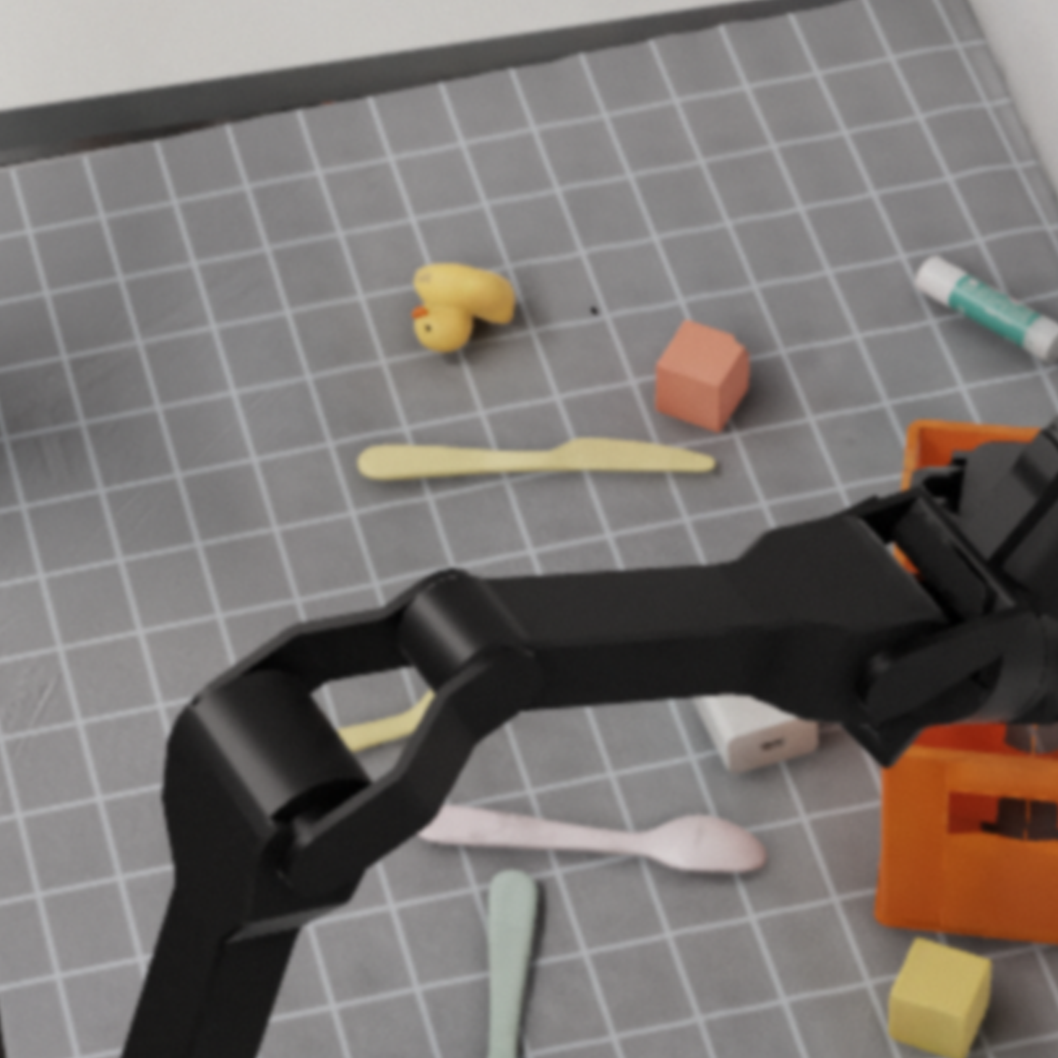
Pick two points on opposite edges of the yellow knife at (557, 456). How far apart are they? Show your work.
Physical size ≈ 16.5 cm
Edges: (357, 462), (692, 453)
Size in the image = √((692 − 357)² + (462 − 453)²) = 335 px
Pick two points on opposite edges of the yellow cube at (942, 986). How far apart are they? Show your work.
Physical size ≈ 4.7 cm
Edges: (922, 1049), (955, 949)
Size in the image = √((955 − 922)² + (1049 − 949)²) = 105 px
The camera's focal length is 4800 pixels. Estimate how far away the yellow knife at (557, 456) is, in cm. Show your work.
Depth = focal length × physical size ÷ size in the image = 4800 × 16.5 ÷ 335 = 236.4 cm
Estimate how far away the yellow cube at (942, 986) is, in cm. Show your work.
Depth = focal length × physical size ÷ size in the image = 4800 × 4.7 ÷ 105 = 214.9 cm
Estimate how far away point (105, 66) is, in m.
2.60
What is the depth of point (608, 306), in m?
2.44
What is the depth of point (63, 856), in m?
2.23
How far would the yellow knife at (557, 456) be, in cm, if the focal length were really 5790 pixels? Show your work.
Depth = focal length × physical size ÷ size in the image = 5790 × 16.5 ÷ 335 = 285.2 cm
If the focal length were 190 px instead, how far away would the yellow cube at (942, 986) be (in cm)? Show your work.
Depth = focal length × physical size ÷ size in the image = 190 × 4.7 ÷ 105 = 8.5 cm
